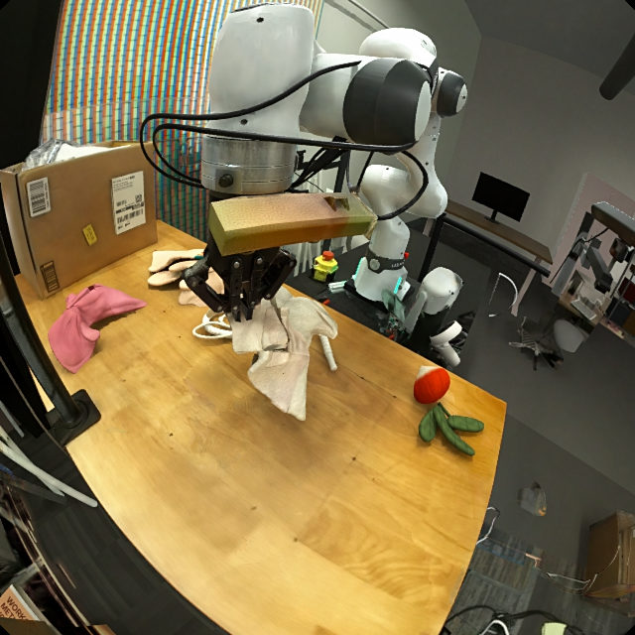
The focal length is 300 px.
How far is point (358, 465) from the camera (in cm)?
40.0
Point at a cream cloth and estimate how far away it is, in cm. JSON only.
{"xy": [161, 277], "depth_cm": 65.1}
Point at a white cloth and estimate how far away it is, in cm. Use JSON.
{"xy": [285, 323], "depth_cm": 38.8}
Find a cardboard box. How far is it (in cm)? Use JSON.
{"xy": [85, 201], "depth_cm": 54.1}
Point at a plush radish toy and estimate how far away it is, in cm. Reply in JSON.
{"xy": [434, 419], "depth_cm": 46.6}
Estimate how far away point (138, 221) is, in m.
0.716
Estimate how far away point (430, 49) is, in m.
0.341
